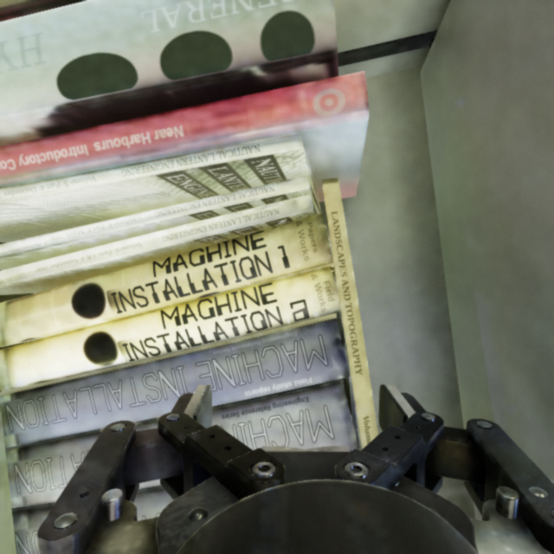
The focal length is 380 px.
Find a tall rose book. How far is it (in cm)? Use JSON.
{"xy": [334, 107], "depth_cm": 16.0}
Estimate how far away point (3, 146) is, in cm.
18.8
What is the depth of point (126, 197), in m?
0.216
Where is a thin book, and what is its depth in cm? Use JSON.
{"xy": [336, 241], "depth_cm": 18.4}
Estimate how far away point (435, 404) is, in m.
0.369
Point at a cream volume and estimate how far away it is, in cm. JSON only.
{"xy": [179, 324], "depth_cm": 23.0}
